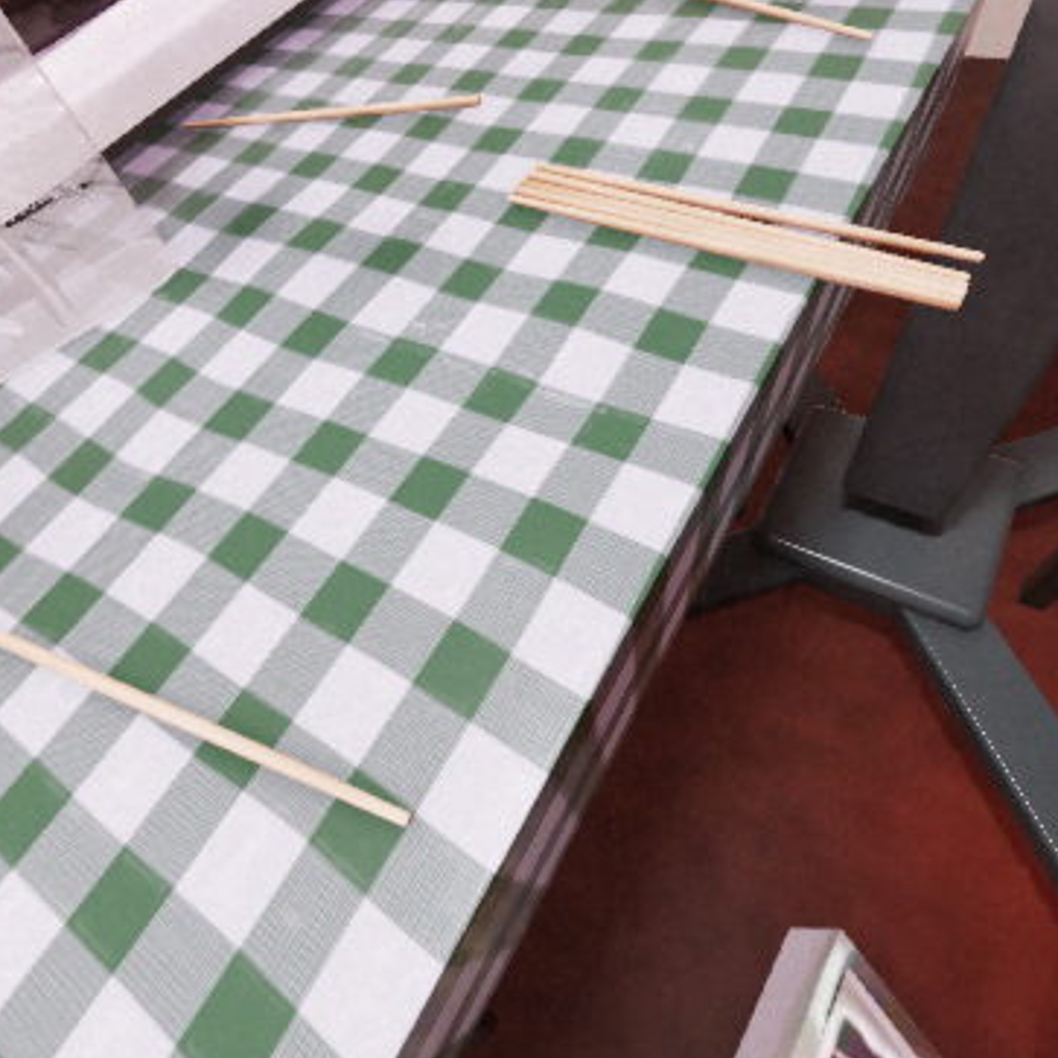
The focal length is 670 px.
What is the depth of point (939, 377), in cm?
63.5
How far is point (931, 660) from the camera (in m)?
0.796
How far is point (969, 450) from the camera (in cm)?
68.5
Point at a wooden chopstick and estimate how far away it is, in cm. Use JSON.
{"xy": [867, 278], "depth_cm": 30.8}
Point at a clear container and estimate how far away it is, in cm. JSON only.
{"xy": [53, 298], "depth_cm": 38.2}
